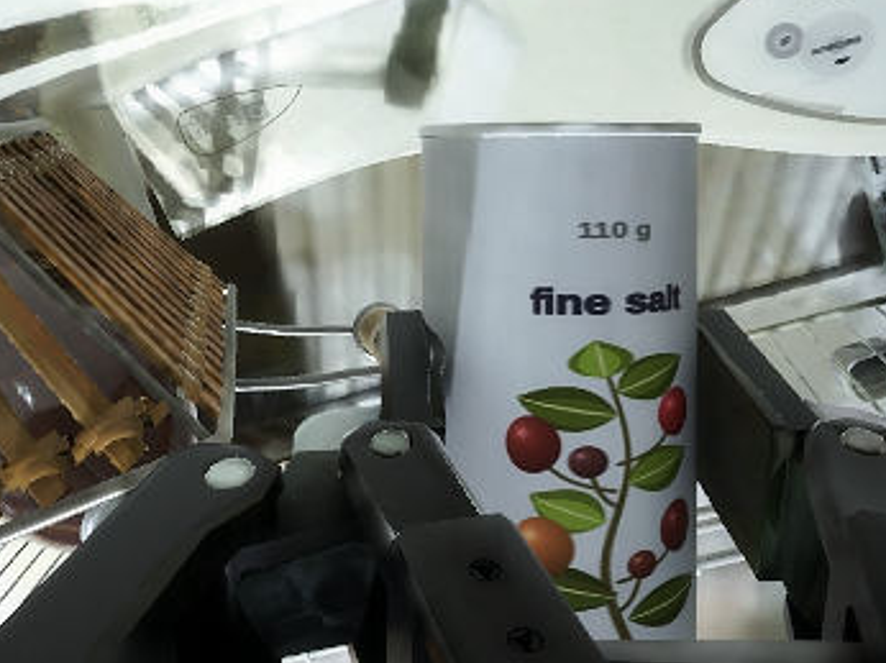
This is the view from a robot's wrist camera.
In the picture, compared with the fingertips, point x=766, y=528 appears lower.
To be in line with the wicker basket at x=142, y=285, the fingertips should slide 0.098 m to the left.
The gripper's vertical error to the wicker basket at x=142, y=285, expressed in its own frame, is 0.059 m down.
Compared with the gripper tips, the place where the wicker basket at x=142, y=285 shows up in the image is higher.
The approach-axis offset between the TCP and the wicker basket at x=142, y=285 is 0.175 m.
